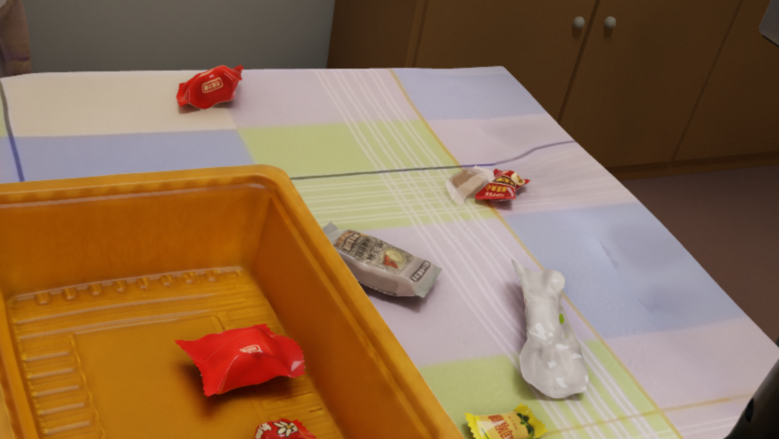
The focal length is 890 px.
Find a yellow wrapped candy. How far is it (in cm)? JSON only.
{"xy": [496, 438], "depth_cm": 50.4}
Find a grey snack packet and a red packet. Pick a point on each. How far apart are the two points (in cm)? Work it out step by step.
Grey snack packet: at (389, 262), depth ~ 58.6 cm
Red packet: at (269, 352), depth ~ 49.0 cm
Gap in the image plane ~ 8.4 cm
Depth gap = 58.6 - 49.0 = 9.6 cm
Distance = sqrt(gap in the image plane**2 + depth gap**2) = sqrt(8.4**2 + 9.6**2) = 12.8 cm
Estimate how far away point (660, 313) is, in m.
0.635
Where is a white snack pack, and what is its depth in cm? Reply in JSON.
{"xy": [566, 375], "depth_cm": 55.5}
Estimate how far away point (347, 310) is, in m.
0.493
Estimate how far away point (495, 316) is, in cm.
60.0
